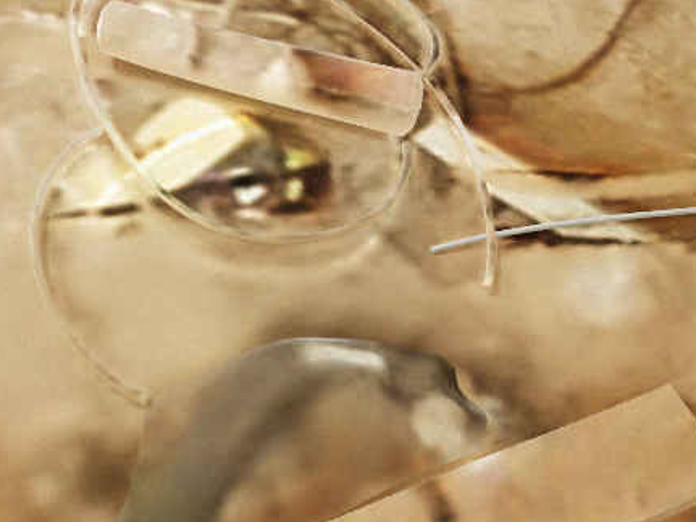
### How far are the short light-brown rod @ (283, 71) and the spot at (249, 44) from each other in metres? Digits only.
0.037

### How far are the spot at (409, 79) and the spot at (630, 469) from each other in metres? Digits only.
0.369

### How far are the spot at (212, 396) and the spot at (627, 420) from each other in metres? Digits only.
0.296

### How far are the spot at (336, 401) and the spot at (259, 46) from each other in metres? Digits only.
0.343

### Does the short light-brown rod @ (283, 71) appear closer to the camera than the spot at (212, 396) in this picture? (yes/no)
no

### Say which is nearer to the lens: the spot at (627, 420) or the spot at (249, 44).
spot at (627, 420)

### What depth would a depth sensor at the camera report for the spot at (409, 79) in metres? Digits only.
0.932

### Check whether the distance from the camera to the spot at (630, 469) exceeds 0.3 meters. (yes/no)
yes

